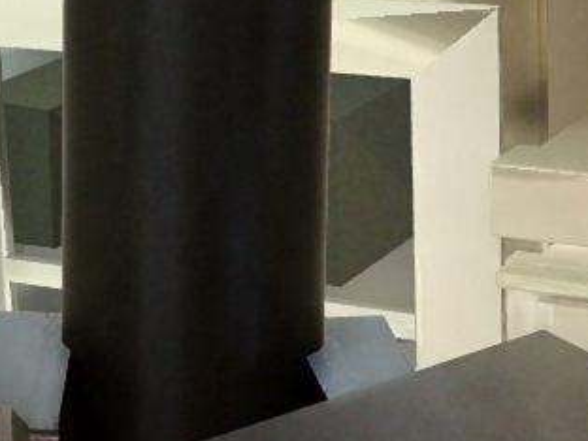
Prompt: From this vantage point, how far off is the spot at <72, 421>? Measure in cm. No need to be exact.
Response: 15 cm

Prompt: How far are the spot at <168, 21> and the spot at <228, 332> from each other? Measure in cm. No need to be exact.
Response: 2 cm

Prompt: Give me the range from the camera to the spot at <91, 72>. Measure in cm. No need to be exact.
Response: 15 cm

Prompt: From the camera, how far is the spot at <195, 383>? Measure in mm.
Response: 150 mm

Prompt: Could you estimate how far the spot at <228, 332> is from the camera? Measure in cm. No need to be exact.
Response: 15 cm

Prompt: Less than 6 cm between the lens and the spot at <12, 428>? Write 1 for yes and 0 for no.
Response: 0

